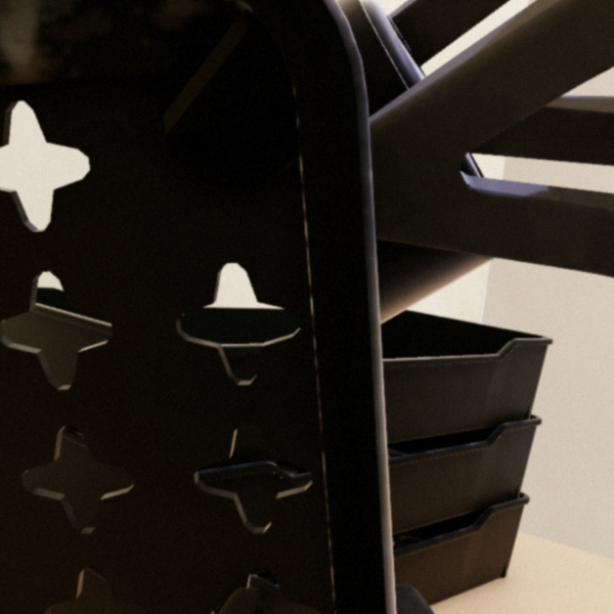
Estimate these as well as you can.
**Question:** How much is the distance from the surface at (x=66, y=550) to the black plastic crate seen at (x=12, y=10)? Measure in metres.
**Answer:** Somewhere around 0.087 m.

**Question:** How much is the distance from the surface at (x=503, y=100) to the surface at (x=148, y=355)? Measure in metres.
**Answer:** Somewhere around 0.057 m.

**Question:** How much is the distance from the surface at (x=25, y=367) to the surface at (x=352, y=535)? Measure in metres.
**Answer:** Somewhere around 0.074 m.

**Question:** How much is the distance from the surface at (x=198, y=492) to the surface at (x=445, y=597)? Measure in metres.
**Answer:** Somewhere around 0.478 m.

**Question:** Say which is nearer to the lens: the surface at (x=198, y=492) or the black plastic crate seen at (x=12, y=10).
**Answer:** The black plastic crate seen at (x=12, y=10) is nearer.

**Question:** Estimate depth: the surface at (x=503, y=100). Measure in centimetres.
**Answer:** I'd say 11.3 cm.

